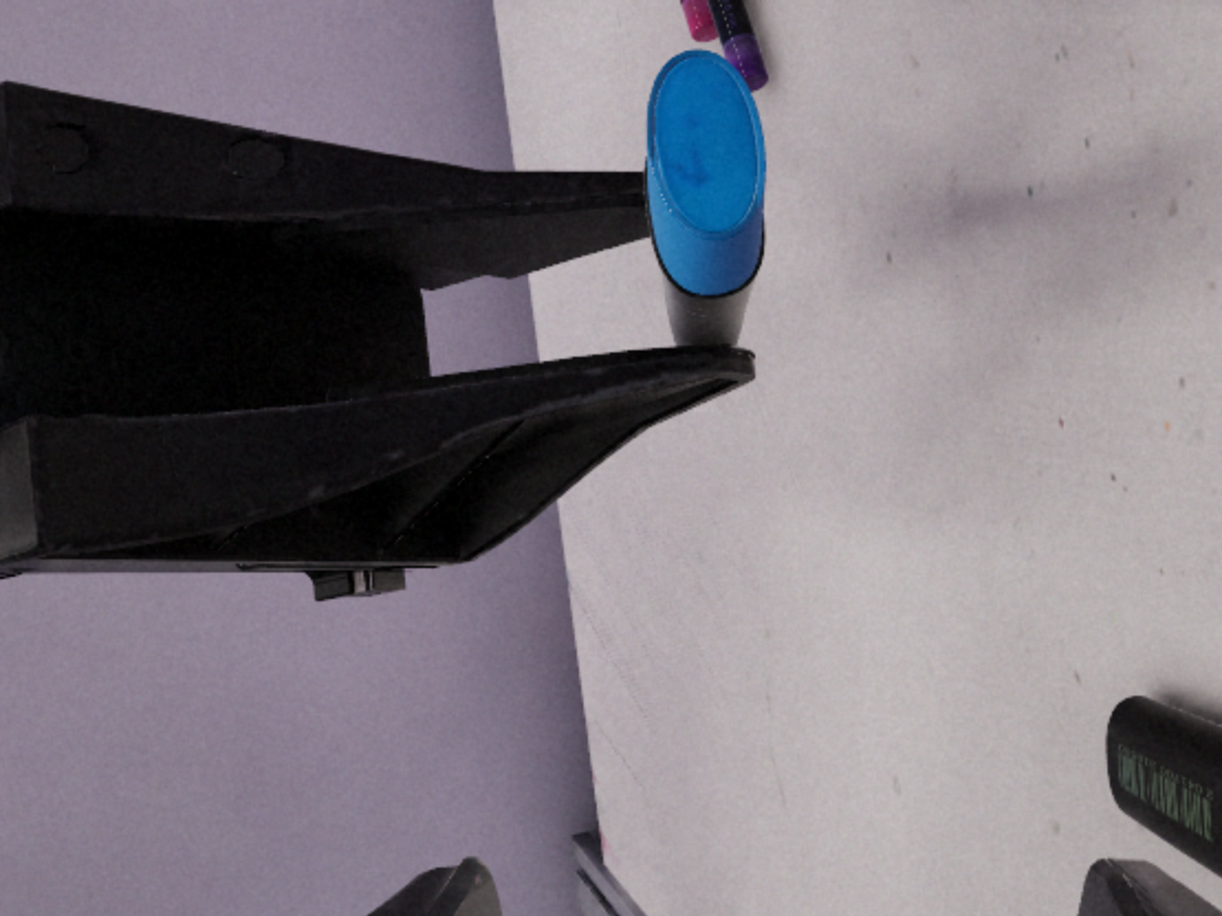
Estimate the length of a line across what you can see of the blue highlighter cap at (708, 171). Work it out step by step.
Actual span ≈ 1.6 cm
Edges: (647, 171), (766, 171)
Apparent span = 766 − 647 = 119 px
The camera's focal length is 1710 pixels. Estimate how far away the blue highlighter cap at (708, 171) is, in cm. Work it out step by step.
Depth = focal length × actual span ÷ apparent span = 1710 × 1.6 ÷ 119 = 23.0 cm
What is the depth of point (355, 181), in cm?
29.2
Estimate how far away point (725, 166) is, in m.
0.225
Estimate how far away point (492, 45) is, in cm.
80.3
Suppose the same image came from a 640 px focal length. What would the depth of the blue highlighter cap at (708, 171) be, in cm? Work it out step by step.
Depth = focal length × actual span ÷ apparent span = 640 × 1.6 ÷ 119 = 8.6 cm
